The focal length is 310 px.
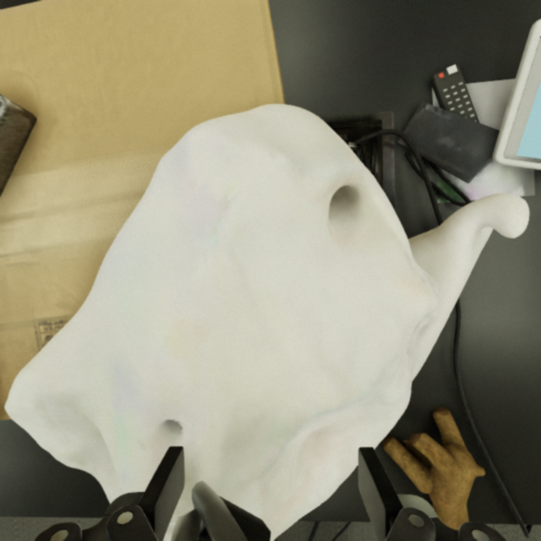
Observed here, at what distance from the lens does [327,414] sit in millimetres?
196

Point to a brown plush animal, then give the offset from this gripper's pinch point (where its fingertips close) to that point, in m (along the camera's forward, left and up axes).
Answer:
(450,475), offset (0.274, -0.257, -0.198)

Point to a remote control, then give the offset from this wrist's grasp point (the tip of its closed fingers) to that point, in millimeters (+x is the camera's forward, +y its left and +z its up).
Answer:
(454, 88), offset (313, -286, 377)

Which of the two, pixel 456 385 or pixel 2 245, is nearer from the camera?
pixel 2 245

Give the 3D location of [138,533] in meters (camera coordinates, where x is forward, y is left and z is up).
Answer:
(0.100, 0.043, -0.086)

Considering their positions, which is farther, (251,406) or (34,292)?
(34,292)

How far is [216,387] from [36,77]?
30.4 cm

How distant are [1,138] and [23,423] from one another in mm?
225

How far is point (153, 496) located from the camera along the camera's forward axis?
118 mm

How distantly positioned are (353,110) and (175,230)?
44.2cm

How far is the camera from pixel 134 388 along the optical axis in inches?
7.03

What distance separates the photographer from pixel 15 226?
0.895 feet

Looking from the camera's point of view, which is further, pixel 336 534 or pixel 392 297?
pixel 336 534

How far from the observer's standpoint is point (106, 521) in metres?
0.110

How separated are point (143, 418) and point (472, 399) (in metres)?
0.546

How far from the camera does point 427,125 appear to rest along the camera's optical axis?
0.483 m

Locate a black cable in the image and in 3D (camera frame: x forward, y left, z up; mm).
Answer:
(460, 391), at (495, -305, -195)

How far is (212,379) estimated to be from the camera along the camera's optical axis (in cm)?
17.5

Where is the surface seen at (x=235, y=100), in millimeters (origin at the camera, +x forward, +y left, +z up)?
(254, 29, 140)

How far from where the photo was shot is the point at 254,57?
0.824 feet
